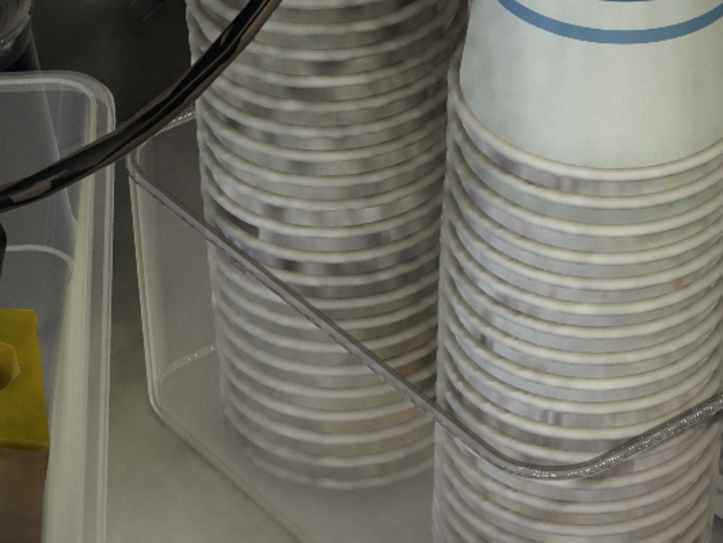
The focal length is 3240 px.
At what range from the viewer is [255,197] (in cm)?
101.4

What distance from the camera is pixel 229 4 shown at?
0.979 metres

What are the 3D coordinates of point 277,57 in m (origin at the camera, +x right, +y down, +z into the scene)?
(-0.025, -0.064, 0.976)

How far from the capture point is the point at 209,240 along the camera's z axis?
1.028 m

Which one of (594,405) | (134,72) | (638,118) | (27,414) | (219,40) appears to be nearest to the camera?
(219,40)

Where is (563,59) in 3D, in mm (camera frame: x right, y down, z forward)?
(54, -57, 871)

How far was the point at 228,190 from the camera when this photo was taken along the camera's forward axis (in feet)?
3.377

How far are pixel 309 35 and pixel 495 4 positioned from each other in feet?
0.336

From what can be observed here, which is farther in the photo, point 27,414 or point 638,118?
point 27,414

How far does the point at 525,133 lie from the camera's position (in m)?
0.889

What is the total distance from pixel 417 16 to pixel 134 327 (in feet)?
0.741

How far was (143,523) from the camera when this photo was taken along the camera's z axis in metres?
1.075

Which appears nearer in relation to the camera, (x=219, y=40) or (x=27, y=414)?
(x=219, y=40)

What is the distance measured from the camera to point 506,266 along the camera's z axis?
0.916 meters

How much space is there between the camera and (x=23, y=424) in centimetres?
106.8

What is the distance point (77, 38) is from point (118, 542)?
9.63 inches

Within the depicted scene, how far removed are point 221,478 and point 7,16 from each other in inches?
6.95
